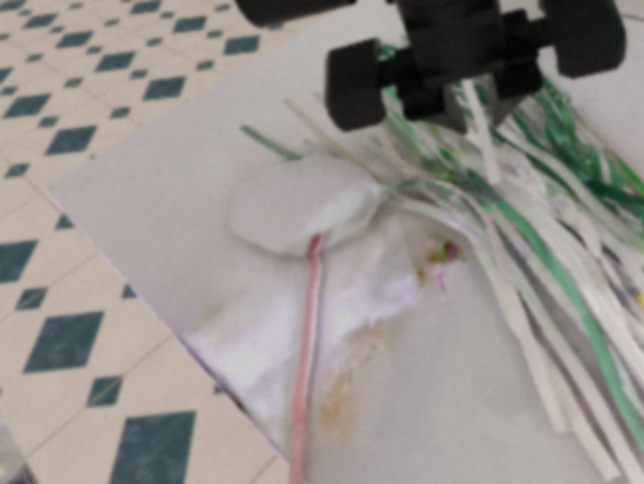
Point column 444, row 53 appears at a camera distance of 276 millimeters.
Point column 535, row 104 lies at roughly 471 millimeters from the camera.
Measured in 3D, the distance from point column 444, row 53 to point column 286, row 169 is 222 millimeters.
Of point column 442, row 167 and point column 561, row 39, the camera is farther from point column 442, row 167.
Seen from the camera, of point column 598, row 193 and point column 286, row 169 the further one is point column 286, row 169.
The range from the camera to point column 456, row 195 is 431 millimeters.
